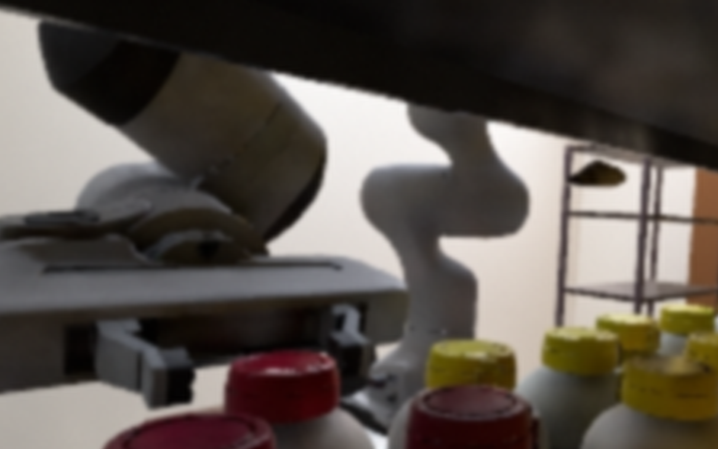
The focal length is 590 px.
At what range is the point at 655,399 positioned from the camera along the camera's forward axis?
0.720 ft

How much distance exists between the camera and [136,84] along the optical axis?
381 mm

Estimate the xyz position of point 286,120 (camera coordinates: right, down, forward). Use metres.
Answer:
(-0.041, -0.068, 0.427)

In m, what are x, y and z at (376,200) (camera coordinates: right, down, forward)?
(0.035, -0.032, 0.874)

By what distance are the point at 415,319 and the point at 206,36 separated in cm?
64.3

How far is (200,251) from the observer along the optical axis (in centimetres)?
35.0

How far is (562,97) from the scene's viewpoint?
413 millimetres

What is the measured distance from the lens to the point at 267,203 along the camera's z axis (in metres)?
0.435

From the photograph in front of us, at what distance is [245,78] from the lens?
1.340 ft

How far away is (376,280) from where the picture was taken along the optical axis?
34.9 cm

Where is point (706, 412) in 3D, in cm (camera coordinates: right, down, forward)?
(14.4, 7.9, 21.3)

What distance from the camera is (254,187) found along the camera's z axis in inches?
16.80

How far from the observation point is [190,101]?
39.2 cm

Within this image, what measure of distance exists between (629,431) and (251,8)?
0.819 ft

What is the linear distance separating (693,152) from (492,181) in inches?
12.79
